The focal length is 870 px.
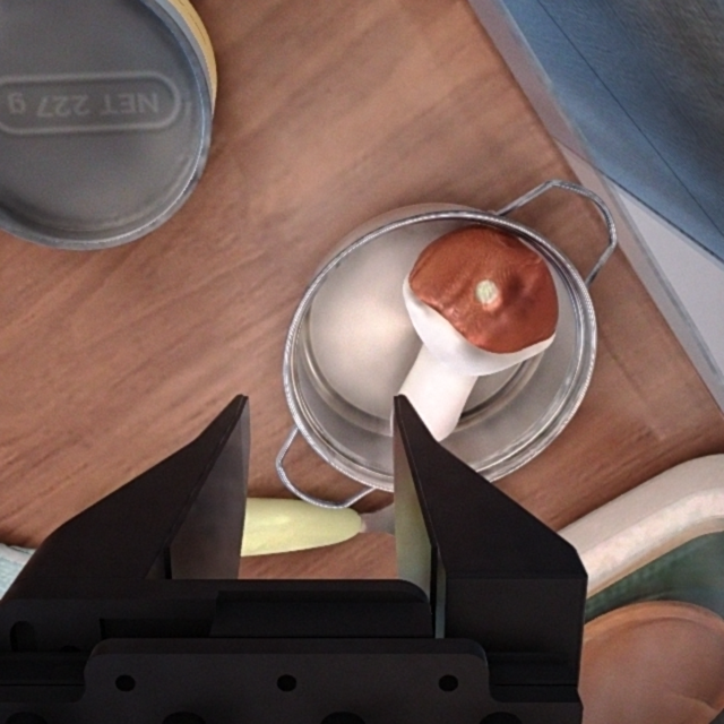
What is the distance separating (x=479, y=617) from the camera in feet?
0.41

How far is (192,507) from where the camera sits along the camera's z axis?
0.476 feet

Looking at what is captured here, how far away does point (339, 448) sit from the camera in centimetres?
28.6

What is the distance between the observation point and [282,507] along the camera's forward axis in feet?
1.04

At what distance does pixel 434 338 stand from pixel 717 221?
0.32 meters

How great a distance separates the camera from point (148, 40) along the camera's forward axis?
0.20 meters

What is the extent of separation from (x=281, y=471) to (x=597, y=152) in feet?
1.74

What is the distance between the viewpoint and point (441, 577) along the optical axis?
0.13m

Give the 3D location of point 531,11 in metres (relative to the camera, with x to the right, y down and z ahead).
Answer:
(0.095, -0.196, 0.487)

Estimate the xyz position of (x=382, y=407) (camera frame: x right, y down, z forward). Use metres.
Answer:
(0.007, 0.016, 0.310)

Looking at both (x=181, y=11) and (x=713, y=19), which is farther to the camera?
(x=713, y=19)

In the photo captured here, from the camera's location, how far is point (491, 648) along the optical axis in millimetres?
127

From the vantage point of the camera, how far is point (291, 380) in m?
0.27

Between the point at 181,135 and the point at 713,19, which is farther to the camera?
the point at 713,19

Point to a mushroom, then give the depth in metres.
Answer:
(496, 320), 0.247 metres

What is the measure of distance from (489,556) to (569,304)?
0.530 feet

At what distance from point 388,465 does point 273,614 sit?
0.18m

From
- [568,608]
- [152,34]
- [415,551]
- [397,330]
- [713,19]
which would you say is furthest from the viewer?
[397,330]
